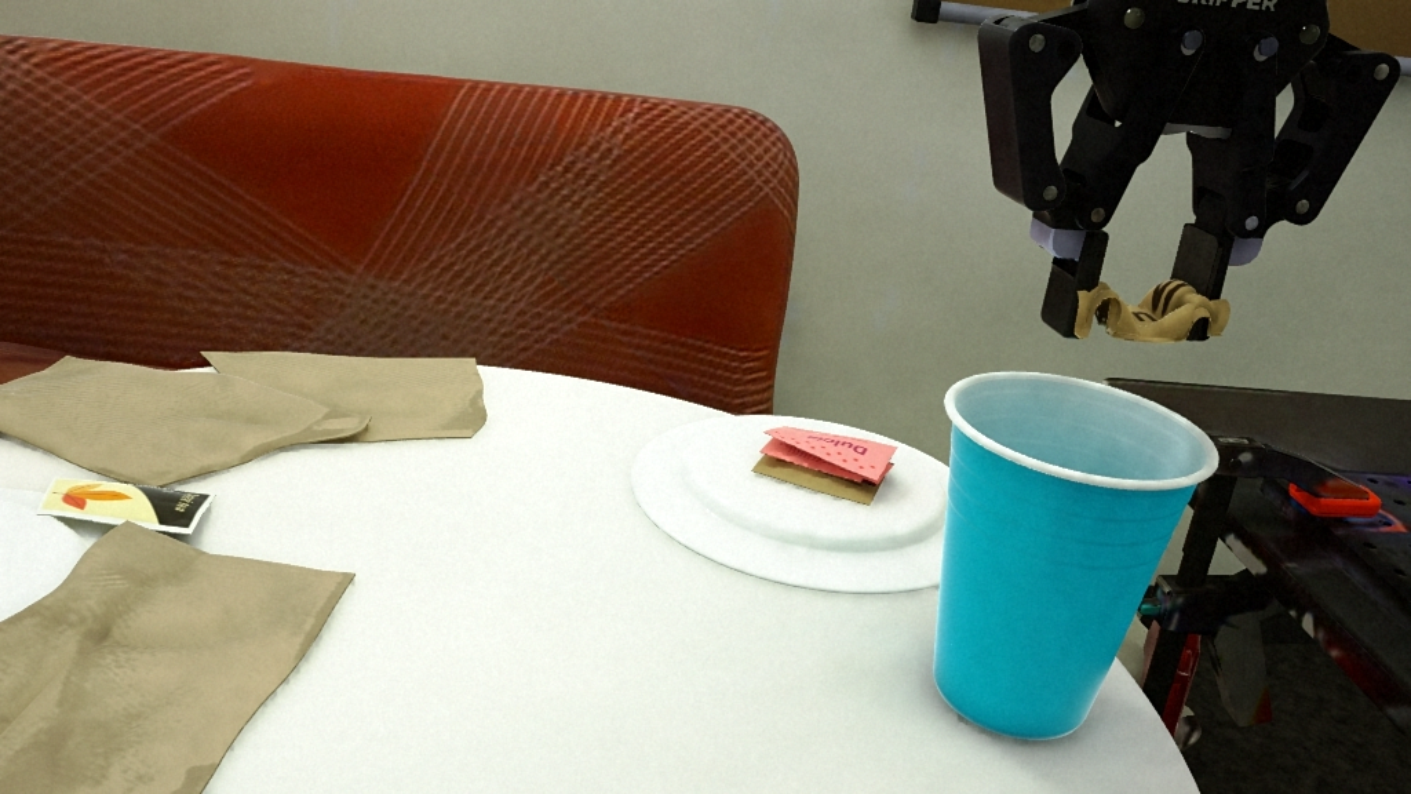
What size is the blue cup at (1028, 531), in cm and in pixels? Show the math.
Physical size ≈ 13.7 cm
Opposite edges: (942, 696), (1105, 386)
Size in pixels = √((1105 − 942)² + (696 − 386)²) = 350 px
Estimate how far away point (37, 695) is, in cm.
39.9
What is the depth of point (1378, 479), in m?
0.693
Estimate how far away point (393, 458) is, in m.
0.602
